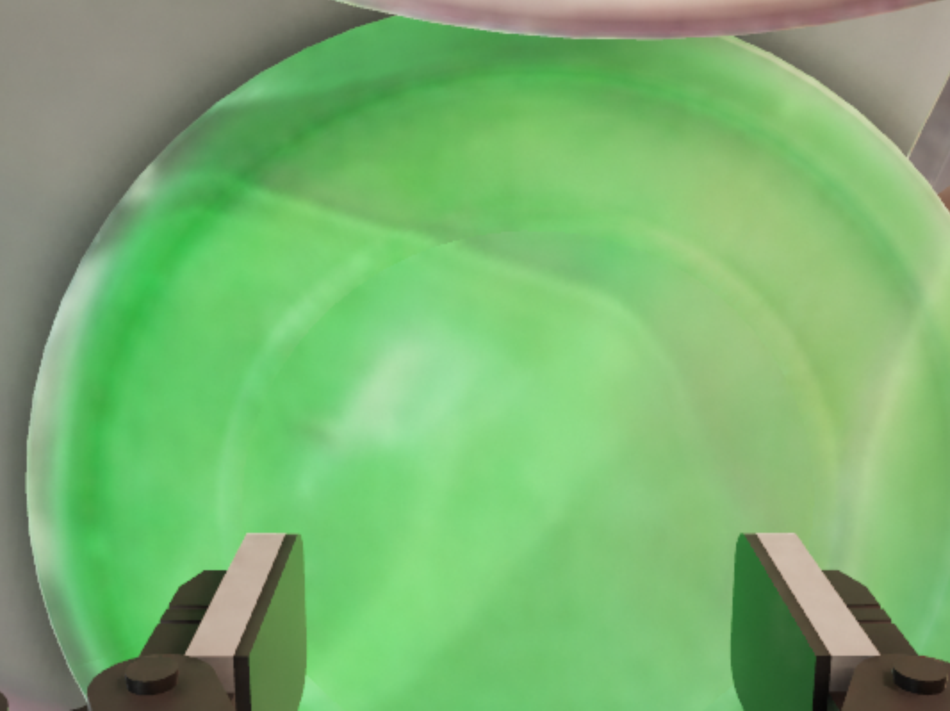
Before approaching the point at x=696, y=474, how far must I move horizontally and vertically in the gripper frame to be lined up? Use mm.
right by 38 millimetres, down by 10 millimetres
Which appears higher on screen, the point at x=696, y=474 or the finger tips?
the point at x=696, y=474
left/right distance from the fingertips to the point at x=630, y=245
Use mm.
right by 23 millimetres
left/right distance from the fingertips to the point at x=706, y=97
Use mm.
right by 36 millimetres
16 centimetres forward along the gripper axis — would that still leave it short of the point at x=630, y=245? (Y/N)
N
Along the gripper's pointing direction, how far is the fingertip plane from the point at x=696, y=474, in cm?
about 8.3 centimetres
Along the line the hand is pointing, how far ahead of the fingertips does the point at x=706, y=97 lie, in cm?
about 8.1 centimetres
